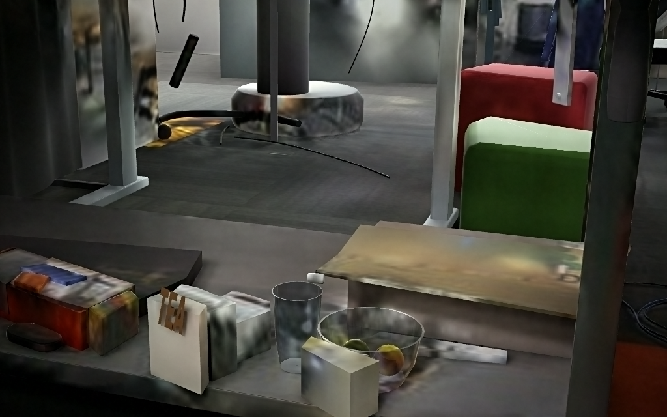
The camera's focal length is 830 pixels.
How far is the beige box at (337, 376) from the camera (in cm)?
108.2
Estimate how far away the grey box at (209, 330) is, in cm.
110.4
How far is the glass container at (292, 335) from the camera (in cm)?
112.2
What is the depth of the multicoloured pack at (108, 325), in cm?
121.4
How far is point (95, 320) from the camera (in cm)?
115.1
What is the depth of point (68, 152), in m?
2.635
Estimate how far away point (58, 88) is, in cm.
255.0
